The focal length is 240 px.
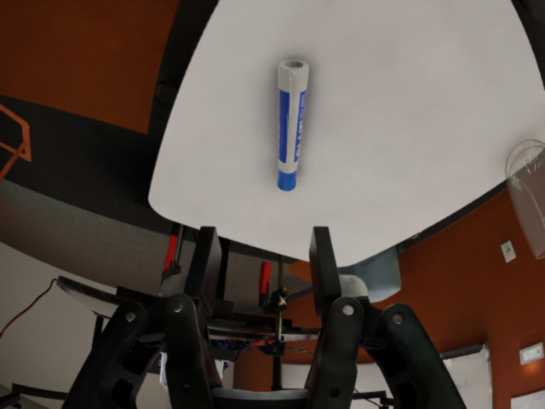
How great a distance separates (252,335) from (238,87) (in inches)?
17.65

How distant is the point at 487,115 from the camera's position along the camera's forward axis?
0.486 feet

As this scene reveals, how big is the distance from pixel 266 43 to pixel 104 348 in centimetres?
17.3

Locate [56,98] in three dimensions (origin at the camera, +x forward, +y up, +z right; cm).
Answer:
(71.7, 47.9, -97.4)

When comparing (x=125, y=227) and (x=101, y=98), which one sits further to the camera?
(x=125, y=227)

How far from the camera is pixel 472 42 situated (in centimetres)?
10.2

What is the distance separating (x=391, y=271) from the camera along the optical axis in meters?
1.365

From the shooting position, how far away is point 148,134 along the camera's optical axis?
37.20 inches

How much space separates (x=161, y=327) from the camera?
0.075m

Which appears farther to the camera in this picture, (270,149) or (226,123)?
(270,149)

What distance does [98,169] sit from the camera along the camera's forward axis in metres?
1.118

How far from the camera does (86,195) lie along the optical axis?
1326 mm

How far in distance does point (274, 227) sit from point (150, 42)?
75.9 centimetres

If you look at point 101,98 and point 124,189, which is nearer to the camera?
point 101,98

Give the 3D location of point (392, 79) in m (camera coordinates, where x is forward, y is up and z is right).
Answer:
(0.141, 0.088, 0.085)

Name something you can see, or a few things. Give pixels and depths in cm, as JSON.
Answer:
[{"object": "marker", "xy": [293, 119], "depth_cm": 15.7}]

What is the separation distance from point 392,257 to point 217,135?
1526 millimetres

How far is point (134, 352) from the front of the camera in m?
0.078
